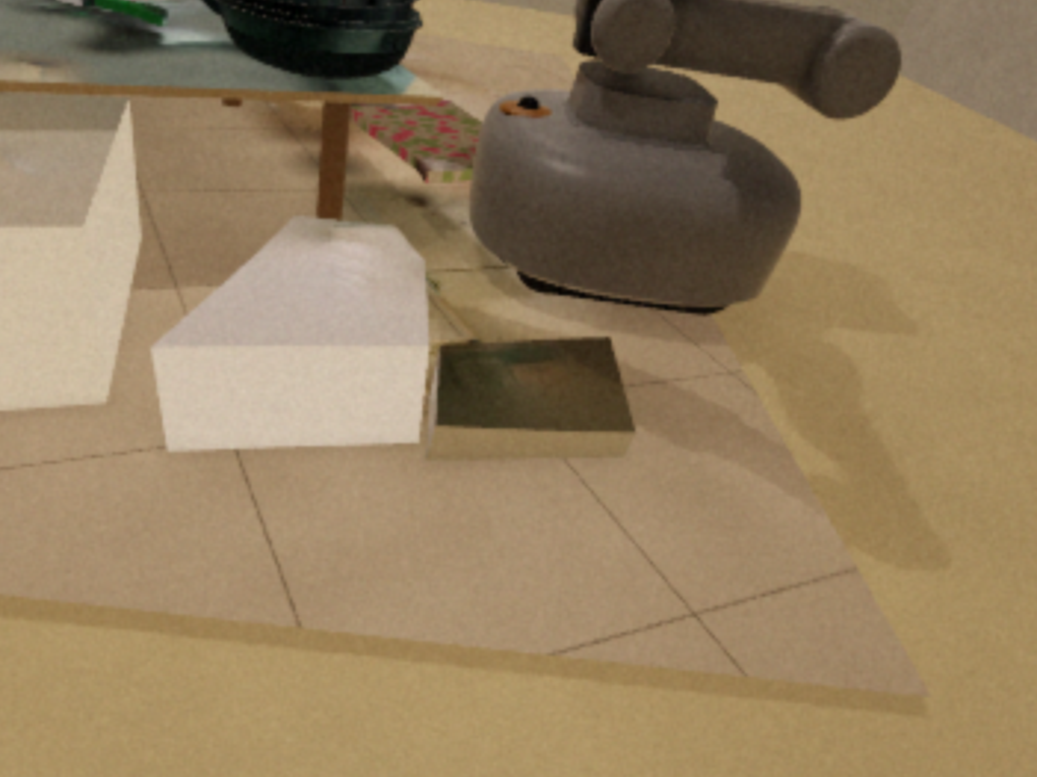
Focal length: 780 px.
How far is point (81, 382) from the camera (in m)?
0.948
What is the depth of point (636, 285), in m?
1.273
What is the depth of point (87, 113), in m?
1.126
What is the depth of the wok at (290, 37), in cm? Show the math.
True span ≈ 27.8 cm
Edge pixels: (225, 29), (405, 53)
Span in the image = √((405 − 225)² + (53 − 29)²) = 182 px
Distance = focal length × true span / span in the image = 780 × 27.8 / 182 = 119.1 cm
